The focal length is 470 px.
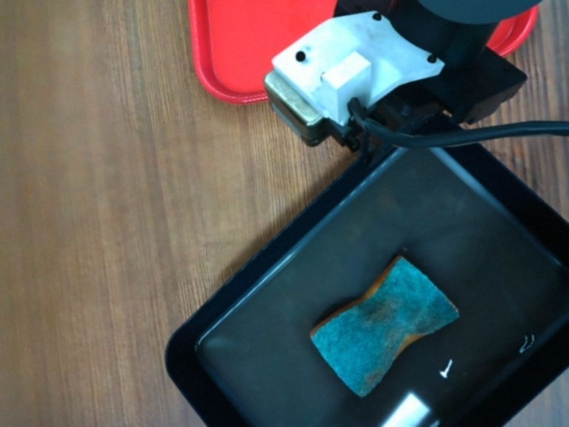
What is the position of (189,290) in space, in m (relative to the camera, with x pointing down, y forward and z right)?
(0.070, 0.427, -0.087)

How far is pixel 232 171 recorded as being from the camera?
0.434m

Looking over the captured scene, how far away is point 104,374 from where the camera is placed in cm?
43.2

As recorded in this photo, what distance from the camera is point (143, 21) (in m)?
0.468

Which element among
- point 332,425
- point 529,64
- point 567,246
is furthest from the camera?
point 529,64

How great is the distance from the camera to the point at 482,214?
0.342 metres

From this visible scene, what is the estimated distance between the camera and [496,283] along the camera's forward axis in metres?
0.333

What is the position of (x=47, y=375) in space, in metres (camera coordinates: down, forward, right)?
(0.152, 0.441, -0.223)

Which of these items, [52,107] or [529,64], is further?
[52,107]

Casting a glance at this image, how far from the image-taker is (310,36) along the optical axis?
241 mm

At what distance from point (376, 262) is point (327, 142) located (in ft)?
0.413

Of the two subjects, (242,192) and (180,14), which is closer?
(242,192)

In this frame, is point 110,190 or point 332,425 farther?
point 110,190

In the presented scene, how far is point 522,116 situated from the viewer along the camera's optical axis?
15.59 inches

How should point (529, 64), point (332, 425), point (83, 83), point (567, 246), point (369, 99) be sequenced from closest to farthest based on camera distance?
1. point (369, 99)
2. point (567, 246)
3. point (332, 425)
4. point (529, 64)
5. point (83, 83)

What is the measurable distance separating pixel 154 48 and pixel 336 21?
275 millimetres

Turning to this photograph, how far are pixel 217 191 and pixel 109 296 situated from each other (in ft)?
0.464

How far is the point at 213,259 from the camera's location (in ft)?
1.401

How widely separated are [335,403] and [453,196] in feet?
0.575

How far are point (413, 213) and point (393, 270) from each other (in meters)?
0.052

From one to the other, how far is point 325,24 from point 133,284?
30.1 cm

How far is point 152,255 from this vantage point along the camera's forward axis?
437 mm

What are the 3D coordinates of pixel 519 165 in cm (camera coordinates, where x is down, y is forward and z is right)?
(-4.0, 39.2, 19.6)
